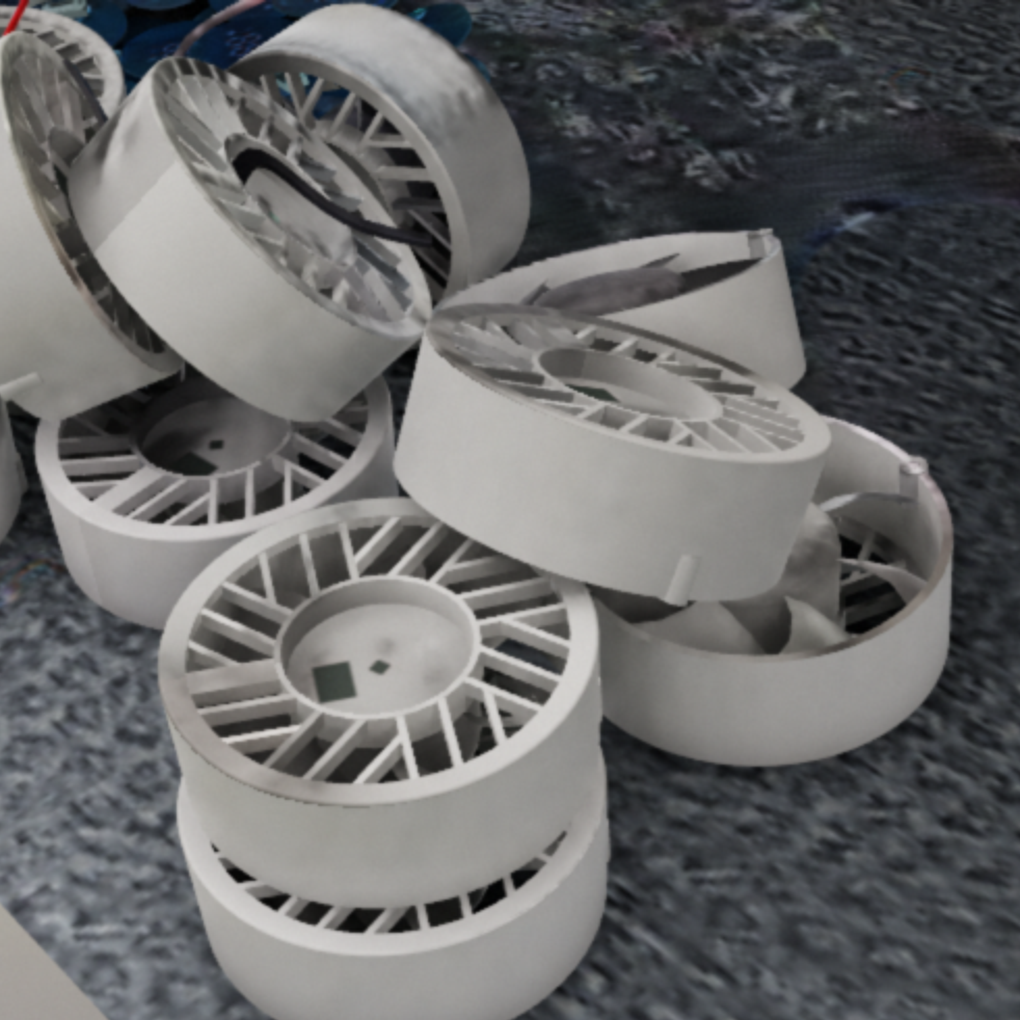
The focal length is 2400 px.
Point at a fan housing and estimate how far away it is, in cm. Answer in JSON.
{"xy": [293, 669], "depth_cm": 41.5}
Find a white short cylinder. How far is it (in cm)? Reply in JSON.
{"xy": [501, 420], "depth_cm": 40.4}
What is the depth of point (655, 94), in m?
0.63
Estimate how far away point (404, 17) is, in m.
0.53
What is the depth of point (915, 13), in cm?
64.2
